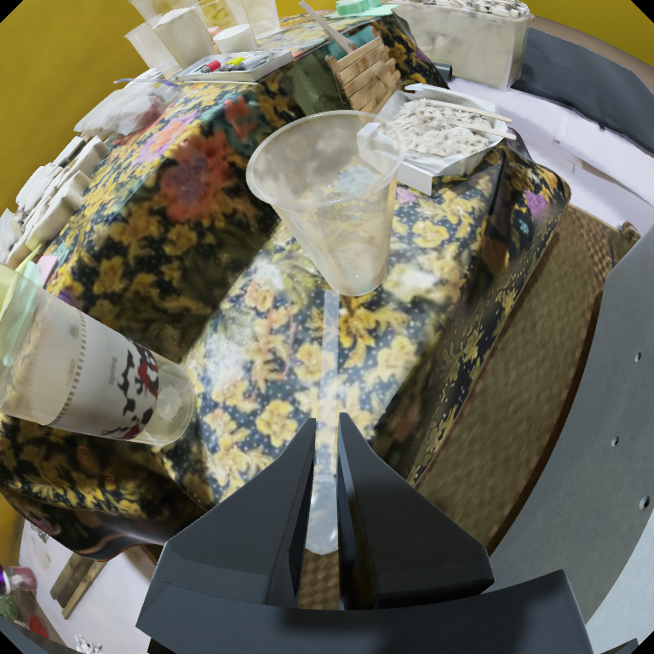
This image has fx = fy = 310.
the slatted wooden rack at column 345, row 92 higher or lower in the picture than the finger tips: Higher.
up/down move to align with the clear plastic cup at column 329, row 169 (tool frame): 3.9 inches up.
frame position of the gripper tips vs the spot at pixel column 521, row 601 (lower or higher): Higher.
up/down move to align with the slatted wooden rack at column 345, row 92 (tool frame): 7.7 inches up.
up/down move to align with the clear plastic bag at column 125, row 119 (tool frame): 6.7 inches up.
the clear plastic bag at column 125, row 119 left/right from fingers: 7.3 inches to the left.
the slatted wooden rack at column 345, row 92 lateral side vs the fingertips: Right.
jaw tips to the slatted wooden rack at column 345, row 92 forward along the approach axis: 9.7 inches.
